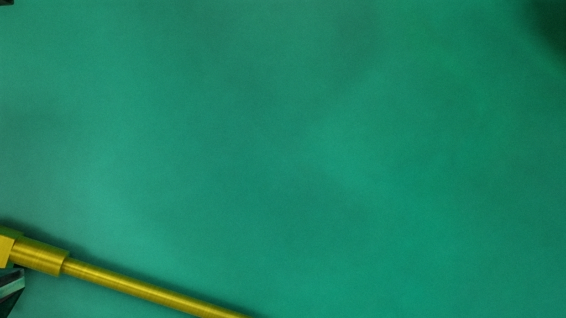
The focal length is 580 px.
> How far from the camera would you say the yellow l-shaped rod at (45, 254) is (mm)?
roughly 209 mm
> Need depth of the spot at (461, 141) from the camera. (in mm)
roughly 228 mm
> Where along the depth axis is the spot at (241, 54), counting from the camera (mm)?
roughly 218 mm
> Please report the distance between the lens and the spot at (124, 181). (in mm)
roughly 219 mm
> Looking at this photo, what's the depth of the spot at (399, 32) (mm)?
roughly 222 mm
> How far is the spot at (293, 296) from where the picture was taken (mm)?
roughly 228 mm
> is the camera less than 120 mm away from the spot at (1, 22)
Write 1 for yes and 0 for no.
0
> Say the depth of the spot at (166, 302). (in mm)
roughly 216 mm
